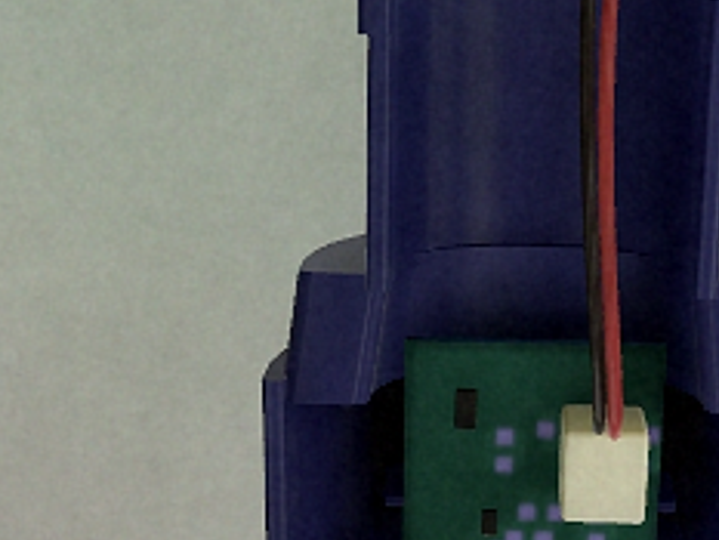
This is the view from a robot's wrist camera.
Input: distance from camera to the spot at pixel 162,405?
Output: 0.242 m
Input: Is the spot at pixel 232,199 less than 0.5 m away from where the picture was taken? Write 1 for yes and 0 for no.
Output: 1
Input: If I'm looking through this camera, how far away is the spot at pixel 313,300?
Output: 0.147 m
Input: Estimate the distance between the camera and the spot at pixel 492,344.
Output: 0.153 m
